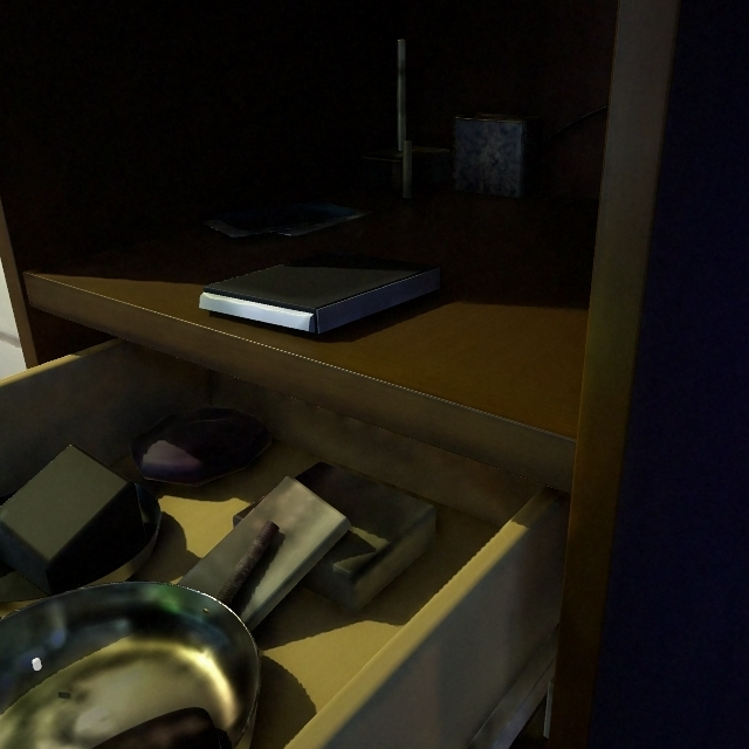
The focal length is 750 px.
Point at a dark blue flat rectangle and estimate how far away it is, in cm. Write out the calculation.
Position in the image: (234, 220)
Edge pixels: (224, 223), (342, 207)
Apparent span = √((342 - 224)² + (223 - 207)²) = 119 px
Actual span ≈ 8.5 cm
Distance = focal length × actual span / apparent span = 750 × 8.5 / 119 = 53.6 cm
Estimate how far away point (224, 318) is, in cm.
34.9
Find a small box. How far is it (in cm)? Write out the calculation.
Position in the image: (482, 164)
Edge pixels: (453, 152), (541, 157)
Apparent span = √((541 - 453)² + (157 - 152)²) = 88 px
Actual span ≈ 7.3 cm
Distance = focal length × actual span / apparent span = 750 × 7.3 / 88 = 62.2 cm
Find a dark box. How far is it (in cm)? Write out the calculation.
Position in the image: (64, 506)
Edge pixels: (19, 572), (126, 477)
Apparent span = √((126 - 19)² + (572 - 477)²) = 143 px
Actual span ≈ 6.5 cm
Distance = focal length × actual span / apparent span = 750 × 6.5 / 143 = 34.1 cm
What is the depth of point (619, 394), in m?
0.23
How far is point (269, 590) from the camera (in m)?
0.33
